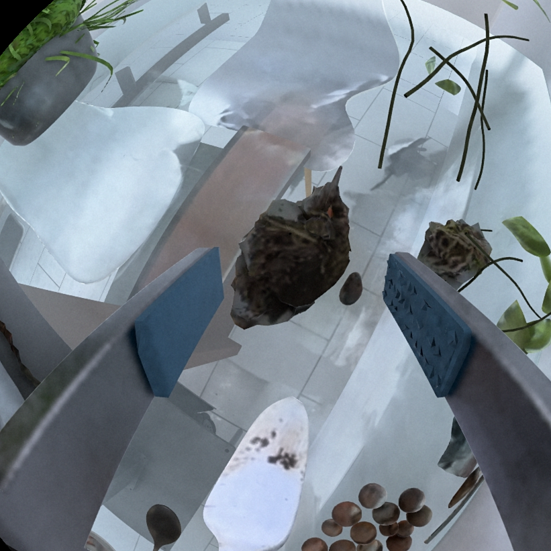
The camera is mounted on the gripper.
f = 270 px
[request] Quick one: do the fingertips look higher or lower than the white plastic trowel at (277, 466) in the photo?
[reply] In the photo, the fingertips appear higher than the white plastic trowel at (277, 466).
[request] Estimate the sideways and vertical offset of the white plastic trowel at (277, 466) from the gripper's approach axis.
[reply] To line the gripper up with the white plastic trowel at (277, 466) in its own frame, it should move 2.0 centimetres left and 15.3 centimetres down.
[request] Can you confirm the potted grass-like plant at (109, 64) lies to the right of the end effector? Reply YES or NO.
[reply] NO
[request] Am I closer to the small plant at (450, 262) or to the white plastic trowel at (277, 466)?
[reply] In the comparison of the small plant at (450, 262) and the white plastic trowel, the gripper's nearest is the small plant.
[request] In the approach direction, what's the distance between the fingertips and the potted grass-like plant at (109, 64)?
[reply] Along where the gripper points, the separation between its tips and the potted grass-like plant at (109, 64) is 22.8 centimetres.
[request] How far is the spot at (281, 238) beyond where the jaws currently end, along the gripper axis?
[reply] The fingertips would come level with the spot at (281, 238) after a forward move of 7.2 centimetres.
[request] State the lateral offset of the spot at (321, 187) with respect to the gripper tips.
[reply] The lateral offset of the spot at (321, 187) from the gripper fingertips is 1.2 centimetres right.
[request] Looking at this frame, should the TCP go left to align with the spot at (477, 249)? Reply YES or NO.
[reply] NO
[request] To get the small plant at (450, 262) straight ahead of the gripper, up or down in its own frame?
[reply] In the gripper frame, pointing straight at the small plant at (450, 262) requires the gripper to move down.
